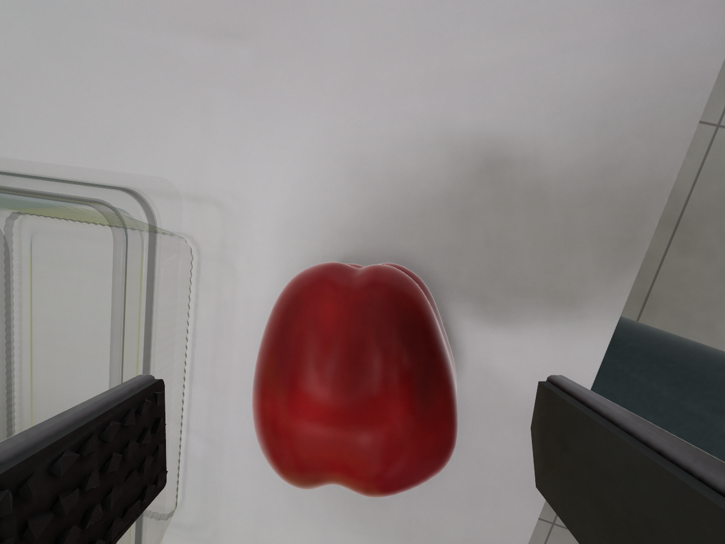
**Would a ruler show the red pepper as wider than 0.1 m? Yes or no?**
No.

